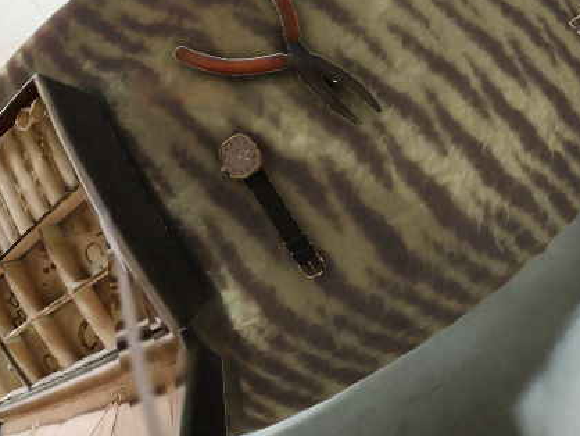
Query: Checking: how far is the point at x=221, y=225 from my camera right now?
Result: 18.6 centimetres
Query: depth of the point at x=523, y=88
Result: 16.2 centimetres
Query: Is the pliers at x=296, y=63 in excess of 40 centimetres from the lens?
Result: no
